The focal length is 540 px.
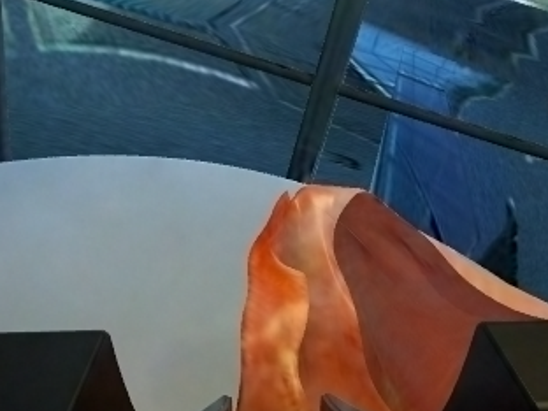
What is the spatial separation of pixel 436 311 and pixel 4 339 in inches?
9.75

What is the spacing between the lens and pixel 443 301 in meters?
0.26

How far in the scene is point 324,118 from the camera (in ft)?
4.00

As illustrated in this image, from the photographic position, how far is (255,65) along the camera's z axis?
48.27 inches

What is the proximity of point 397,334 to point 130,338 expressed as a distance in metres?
0.24

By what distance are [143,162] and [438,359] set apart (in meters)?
0.43

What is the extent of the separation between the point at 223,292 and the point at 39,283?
0.515 ft

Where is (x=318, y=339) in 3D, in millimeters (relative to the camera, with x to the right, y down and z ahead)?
(16, 46, 197)

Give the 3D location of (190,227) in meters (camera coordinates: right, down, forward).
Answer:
(-0.086, 0.019, 0.555)

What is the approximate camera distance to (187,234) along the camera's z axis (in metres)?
0.55

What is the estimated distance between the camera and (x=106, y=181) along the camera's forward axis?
1.911 ft

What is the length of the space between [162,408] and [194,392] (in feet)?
0.08

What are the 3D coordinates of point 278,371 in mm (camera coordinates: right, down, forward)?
(1, 46, 158)

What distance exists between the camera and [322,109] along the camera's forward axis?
1207 millimetres

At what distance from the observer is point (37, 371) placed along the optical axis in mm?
45

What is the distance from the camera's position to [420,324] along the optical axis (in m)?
0.28

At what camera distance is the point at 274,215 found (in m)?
0.20
